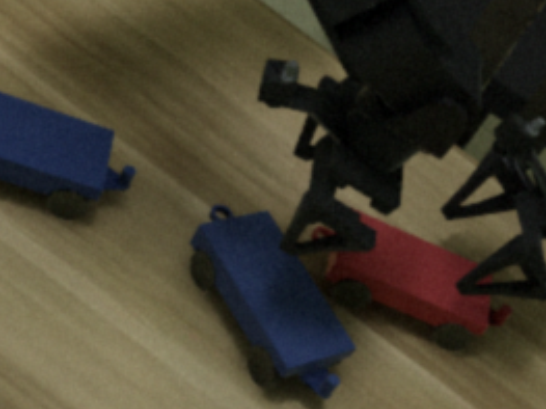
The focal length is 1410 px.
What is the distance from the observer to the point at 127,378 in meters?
1.088

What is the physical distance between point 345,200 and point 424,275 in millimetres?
130

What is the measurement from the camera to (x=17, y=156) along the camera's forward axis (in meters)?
1.130

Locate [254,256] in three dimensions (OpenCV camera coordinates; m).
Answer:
(-0.015, 0.043, 1.163)

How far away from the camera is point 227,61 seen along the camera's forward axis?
138.6 centimetres

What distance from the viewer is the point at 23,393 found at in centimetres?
104.3

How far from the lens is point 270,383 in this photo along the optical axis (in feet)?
3.667

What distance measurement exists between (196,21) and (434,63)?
47.8 centimetres

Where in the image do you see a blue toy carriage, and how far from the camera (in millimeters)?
(225, 256), 1150 millimeters

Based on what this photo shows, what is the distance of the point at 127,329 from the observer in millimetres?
1120

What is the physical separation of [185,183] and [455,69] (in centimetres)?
34.2

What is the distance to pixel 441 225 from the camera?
4.447 feet

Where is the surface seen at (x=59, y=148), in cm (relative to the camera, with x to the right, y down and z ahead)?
(-17.3, -4.5, 115.4)

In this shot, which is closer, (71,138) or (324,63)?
(71,138)

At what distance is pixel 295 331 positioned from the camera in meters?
1.127

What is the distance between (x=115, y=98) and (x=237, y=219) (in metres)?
0.187
